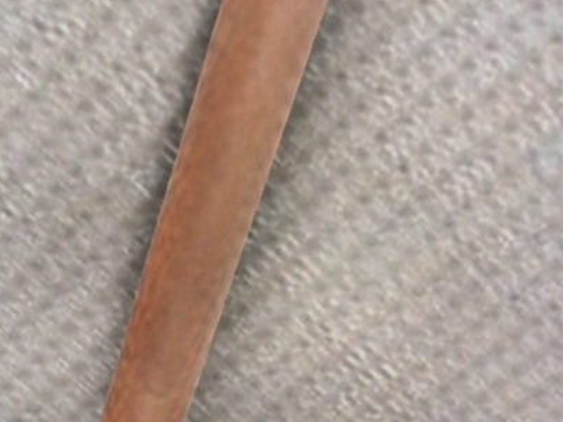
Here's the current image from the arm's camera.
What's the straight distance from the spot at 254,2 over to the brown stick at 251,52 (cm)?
1.1
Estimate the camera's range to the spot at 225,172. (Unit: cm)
11.6
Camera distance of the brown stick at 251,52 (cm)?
11.0
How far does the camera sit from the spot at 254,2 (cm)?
10.9
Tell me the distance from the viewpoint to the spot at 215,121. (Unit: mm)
114
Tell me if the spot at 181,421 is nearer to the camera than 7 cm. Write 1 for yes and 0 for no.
0
